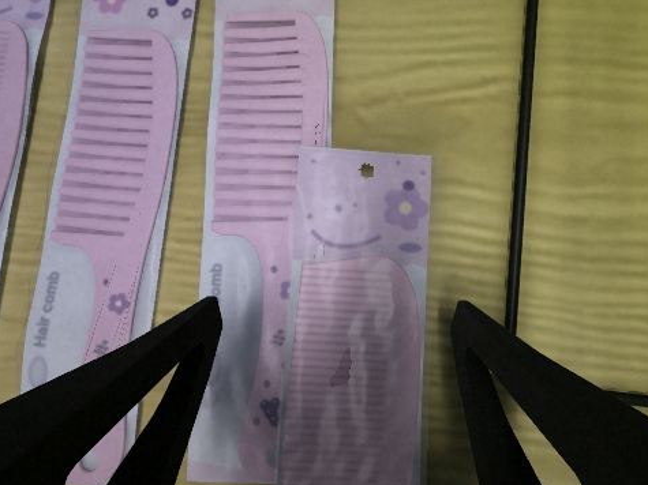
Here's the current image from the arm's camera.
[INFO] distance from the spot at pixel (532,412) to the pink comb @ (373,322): 7.6 cm
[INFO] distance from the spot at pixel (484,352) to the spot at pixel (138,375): 8.2 cm
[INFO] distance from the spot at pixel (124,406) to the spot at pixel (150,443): 2.8 cm
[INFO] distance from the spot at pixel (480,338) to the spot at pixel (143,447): 9.3 cm
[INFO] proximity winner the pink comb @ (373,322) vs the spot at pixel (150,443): The spot at pixel (150,443)
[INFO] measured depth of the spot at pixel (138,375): 7.3 cm
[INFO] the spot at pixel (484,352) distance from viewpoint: 8.4 cm
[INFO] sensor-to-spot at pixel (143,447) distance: 8.9 cm
